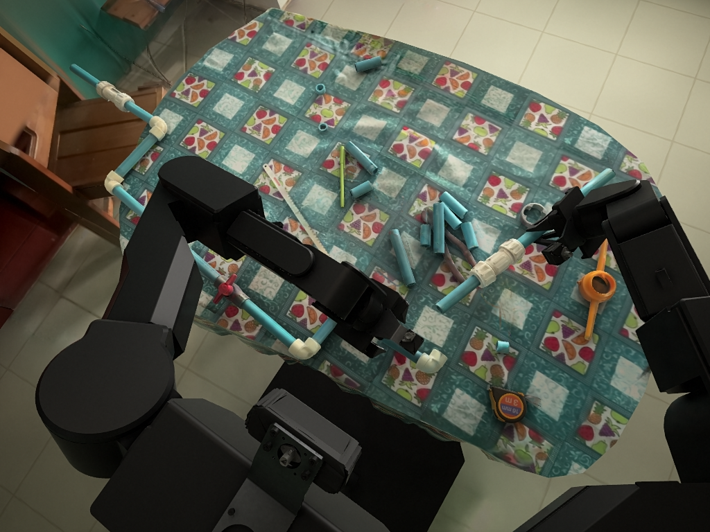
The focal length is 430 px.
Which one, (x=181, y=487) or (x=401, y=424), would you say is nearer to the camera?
(x=181, y=487)

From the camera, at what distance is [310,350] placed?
0.792 metres

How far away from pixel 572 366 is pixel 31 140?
1690mm

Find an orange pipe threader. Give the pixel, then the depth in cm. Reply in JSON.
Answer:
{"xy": [589, 294], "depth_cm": 79.7}

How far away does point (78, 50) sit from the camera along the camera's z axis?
183.3 centimetres

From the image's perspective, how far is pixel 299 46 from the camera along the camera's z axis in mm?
1061

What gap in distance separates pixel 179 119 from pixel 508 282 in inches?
33.05

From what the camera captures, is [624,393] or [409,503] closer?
[624,393]

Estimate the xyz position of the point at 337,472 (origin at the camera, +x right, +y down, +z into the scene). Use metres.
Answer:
(-0.013, 0.157, 0.325)

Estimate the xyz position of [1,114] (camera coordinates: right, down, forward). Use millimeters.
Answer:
(-1080, -462, 1307)

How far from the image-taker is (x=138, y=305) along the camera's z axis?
503 millimetres

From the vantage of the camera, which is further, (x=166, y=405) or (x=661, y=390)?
(x=661, y=390)

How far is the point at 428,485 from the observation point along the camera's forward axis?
3.973ft

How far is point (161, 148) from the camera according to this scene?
1.006 m

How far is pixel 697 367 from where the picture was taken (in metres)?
0.423

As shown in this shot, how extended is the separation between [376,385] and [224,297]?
1.124ft

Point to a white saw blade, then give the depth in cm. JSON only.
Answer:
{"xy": [309, 229], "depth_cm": 91.0}

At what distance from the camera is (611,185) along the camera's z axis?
63.0cm

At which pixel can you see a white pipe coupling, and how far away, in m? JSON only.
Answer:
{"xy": [500, 260], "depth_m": 0.735}
